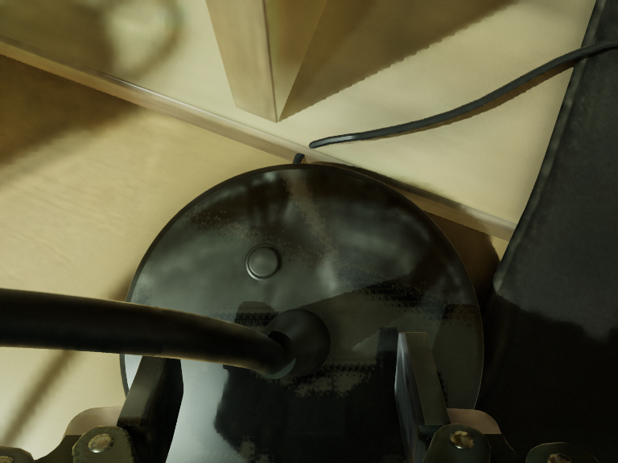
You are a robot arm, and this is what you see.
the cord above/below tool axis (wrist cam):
Up by 5 cm
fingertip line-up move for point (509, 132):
Right by 8 cm, then up by 4 cm
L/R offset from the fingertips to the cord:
Right by 6 cm
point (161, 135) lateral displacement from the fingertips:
Left by 5 cm
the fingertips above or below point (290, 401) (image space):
Above
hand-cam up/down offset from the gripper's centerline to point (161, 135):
Up by 4 cm
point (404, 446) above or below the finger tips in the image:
Below
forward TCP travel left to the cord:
6 cm
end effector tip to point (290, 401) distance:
3 cm
